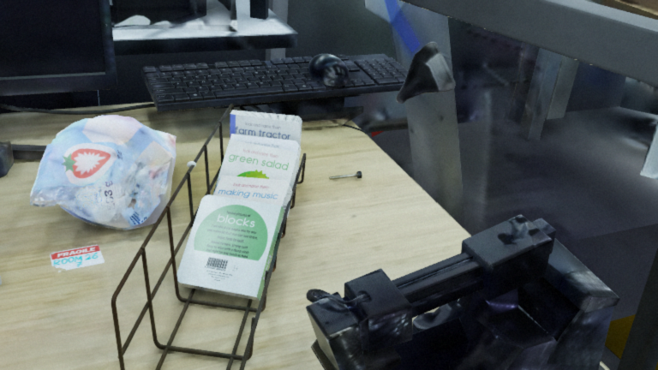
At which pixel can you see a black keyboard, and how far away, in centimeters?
(378,75), 107.5 centimeters

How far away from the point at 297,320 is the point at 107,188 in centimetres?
25.8

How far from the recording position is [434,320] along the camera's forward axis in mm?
593

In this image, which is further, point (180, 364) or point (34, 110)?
point (34, 110)

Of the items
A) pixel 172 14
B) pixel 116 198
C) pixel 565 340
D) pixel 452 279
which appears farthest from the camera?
pixel 172 14

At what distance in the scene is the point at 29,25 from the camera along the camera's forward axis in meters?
0.874

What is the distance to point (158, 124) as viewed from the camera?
100.5 cm

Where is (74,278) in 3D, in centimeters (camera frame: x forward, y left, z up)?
(67.0, 26.3, -9.7)

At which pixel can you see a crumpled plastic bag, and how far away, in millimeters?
(122, 194), 719 millimeters

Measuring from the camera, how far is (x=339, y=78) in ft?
3.292

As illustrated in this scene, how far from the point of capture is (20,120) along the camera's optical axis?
0.977 m

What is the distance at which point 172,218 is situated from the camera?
2.564ft

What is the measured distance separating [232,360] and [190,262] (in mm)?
125

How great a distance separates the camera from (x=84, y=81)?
92.0cm

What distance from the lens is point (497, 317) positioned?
542 mm

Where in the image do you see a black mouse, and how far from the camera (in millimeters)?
(327, 68), 1008 millimeters

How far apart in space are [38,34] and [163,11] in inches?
11.95

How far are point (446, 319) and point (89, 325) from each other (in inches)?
13.14

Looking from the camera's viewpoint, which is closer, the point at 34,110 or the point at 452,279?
the point at 452,279

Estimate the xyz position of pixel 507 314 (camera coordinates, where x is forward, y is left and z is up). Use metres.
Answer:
(0.546, -0.150, -0.109)

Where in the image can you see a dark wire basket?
(152, 295)

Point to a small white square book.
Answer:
(220, 247)
